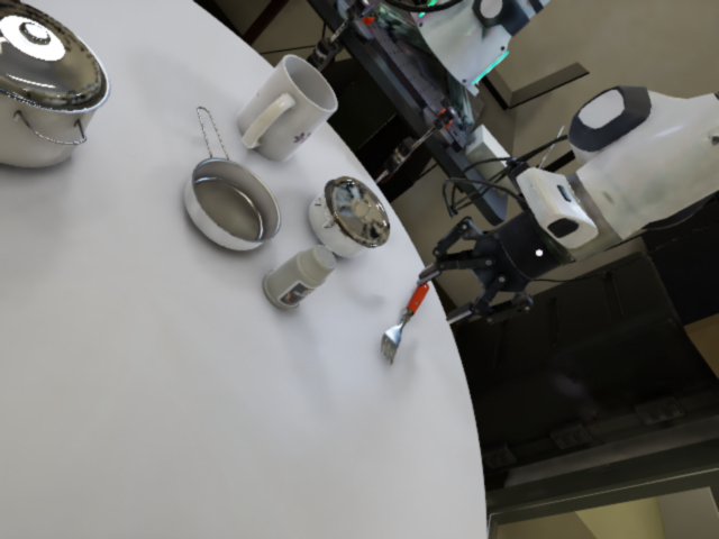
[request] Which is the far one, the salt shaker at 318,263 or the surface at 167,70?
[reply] surface at 167,70
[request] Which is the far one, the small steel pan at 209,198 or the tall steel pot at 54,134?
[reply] small steel pan
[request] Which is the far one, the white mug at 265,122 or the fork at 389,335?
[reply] fork
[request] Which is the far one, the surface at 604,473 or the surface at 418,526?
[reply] surface at 604,473
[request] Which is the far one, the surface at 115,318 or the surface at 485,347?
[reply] surface at 485,347
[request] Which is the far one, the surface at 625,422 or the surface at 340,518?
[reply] surface at 625,422
